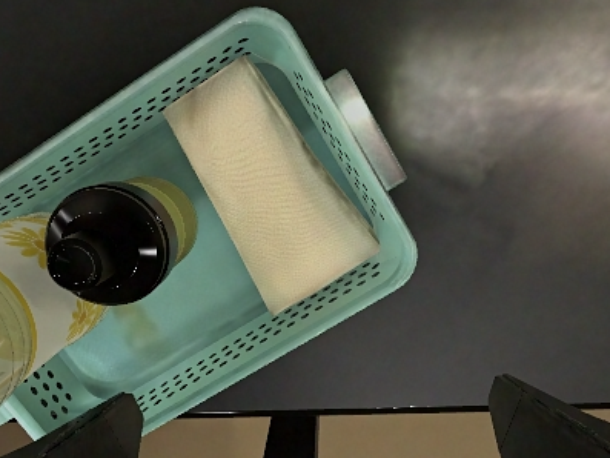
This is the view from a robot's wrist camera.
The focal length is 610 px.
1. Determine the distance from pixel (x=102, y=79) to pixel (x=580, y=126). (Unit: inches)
The distance is about 12 inches.
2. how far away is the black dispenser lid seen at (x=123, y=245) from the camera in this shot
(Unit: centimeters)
About 32 centimeters from the camera.
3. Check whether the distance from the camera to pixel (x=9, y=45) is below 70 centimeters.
yes
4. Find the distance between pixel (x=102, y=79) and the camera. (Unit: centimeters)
It's about 41 centimeters away.
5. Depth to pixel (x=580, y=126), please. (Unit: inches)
16 inches, roughly.
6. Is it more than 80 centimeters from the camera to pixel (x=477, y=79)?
no
